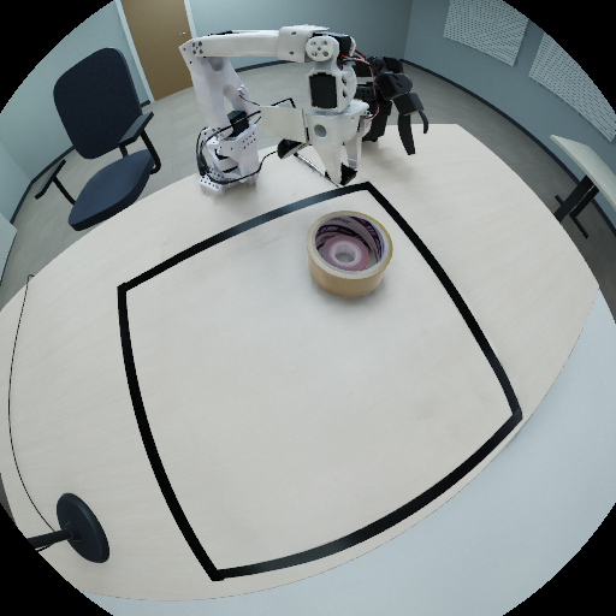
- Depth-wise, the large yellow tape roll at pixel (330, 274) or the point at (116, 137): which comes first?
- The large yellow tape roll at pixel (330, 274).
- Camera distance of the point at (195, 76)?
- Close to 178 mm.
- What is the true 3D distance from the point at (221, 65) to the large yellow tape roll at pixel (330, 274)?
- About 292 mm, straight-line.
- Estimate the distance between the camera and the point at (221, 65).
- Estimated at 187 mm.
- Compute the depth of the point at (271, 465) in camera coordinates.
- Estimated at 214 mm.
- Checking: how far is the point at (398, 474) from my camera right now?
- Depth: 206 mm.
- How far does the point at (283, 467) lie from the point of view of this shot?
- Estimated at 213 mm.
